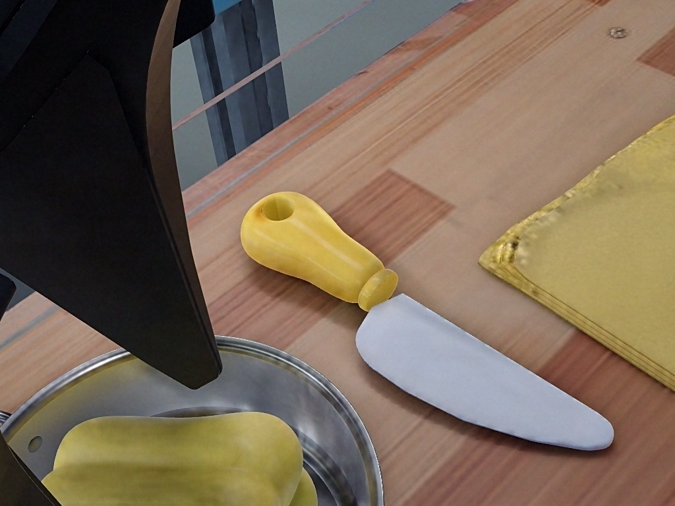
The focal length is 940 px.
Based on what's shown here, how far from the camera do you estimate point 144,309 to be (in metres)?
0.21

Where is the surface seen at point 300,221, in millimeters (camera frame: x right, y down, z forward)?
(-12, -10, 289)

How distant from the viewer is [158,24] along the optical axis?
5.87 inches

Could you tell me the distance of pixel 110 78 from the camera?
158 millimetres

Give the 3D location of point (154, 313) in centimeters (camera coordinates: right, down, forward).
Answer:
(-4.0, 1.3, 20.6)

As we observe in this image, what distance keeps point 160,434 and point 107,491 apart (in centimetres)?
1.7

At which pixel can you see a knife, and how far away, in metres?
[328,263], 0.281 metres

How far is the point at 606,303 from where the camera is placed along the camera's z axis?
276mm

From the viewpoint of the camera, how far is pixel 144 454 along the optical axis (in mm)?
208

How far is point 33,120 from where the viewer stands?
17.1 centimetres

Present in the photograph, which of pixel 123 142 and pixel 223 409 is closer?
pixel 123 142

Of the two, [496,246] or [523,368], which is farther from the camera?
[496,246]

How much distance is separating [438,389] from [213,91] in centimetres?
38.3

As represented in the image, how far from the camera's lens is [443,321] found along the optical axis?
0.27m

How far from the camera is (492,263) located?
0.957 ft

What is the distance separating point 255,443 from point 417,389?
68 millimetres

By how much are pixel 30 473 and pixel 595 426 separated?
0.514ft

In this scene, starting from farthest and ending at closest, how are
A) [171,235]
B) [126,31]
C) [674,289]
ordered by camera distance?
[674,289], [171,235], [126,31]
